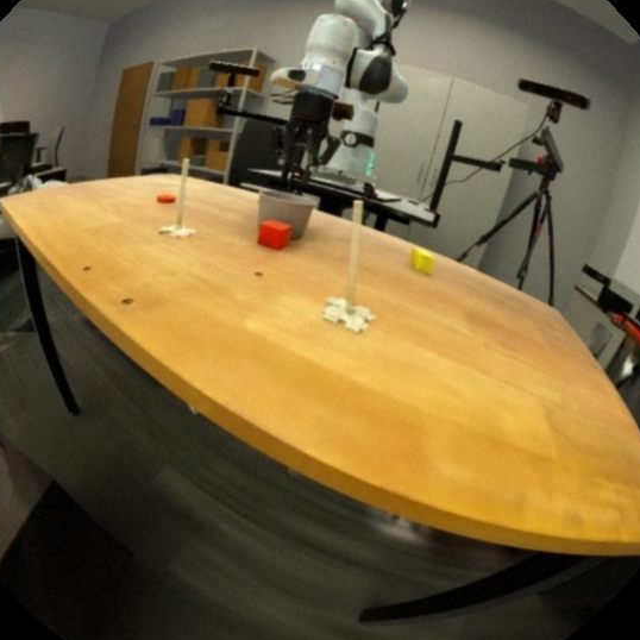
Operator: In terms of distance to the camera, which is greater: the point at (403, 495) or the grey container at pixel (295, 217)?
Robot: the grey container at pixel (295, 217)
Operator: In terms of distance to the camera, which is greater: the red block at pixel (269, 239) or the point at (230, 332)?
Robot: the red block at pixel (269, 239)
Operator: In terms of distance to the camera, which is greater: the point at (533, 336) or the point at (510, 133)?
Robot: the point at (510, 133)
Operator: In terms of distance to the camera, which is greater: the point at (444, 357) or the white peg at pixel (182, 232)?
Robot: the white peg at pixel (182, 232)
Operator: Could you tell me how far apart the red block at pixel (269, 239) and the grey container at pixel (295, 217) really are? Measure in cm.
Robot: 5.8 cm
